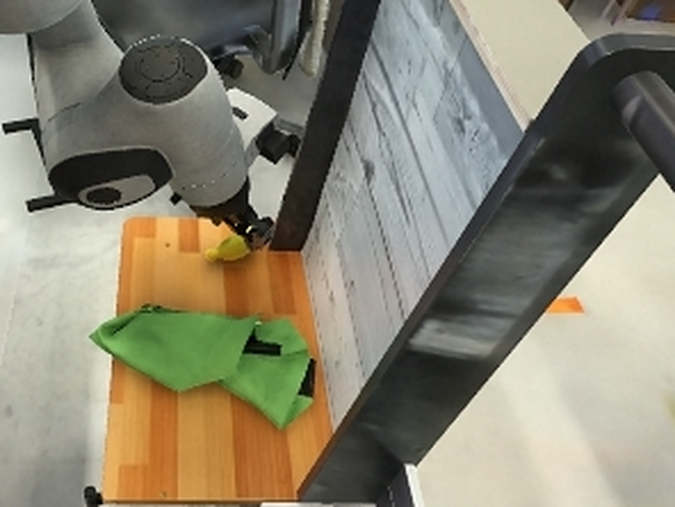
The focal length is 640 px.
please estimate depth for the green cloth at <151, 345>
Roughly is fine.
Answer:
70 cm
Can you tell me whether the spot at <491, 398> or the spot at <140, 179> is closer to the camera?
Answer:
the spot at <140, 179>
Distance of the spot at <352, 26> from the lens? Roughly is fine.
Answer:
64 cm
Could you estimate how far the spot at <628, 119> is from the camera? Roughly is fine.
Answer:
30 cm
Is the spot at <238, 455> nearer than 100 cm to the camera or not? Write 1 for yes and 0 for no.
Answer:
1
How far from the green cloth at <151, 345> is the spot at <436, 14>? Roughly is fine.
Answer:
45 cm
Estimate depth: the spot at <167, 208>. Roughly is fine.
Answer:
166 cm
I'd like to know the distance between the spot at <352, 26> and the spot at <140, 179>. Roughly is fine.
Answer:
26 cm
